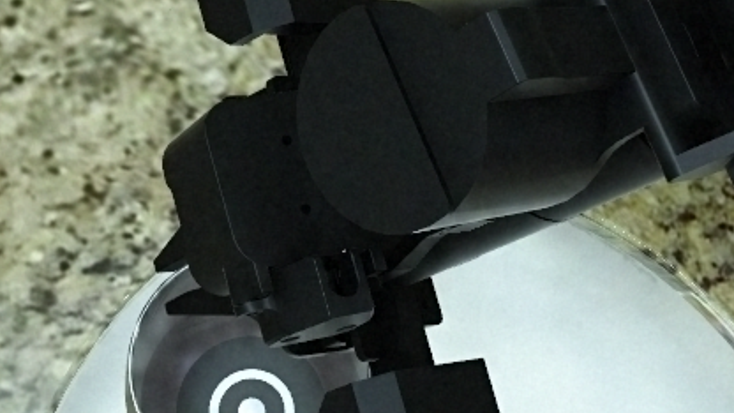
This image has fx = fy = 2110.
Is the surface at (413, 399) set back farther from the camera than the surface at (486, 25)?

Yep

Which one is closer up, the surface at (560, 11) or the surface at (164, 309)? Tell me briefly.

The surface at (560, 11), I think.

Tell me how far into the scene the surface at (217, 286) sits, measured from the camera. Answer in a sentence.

That's 58.6 centimetres.

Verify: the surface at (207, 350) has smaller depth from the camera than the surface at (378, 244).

Nope

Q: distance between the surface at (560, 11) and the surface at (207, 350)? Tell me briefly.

roughly 30.1 centimetres

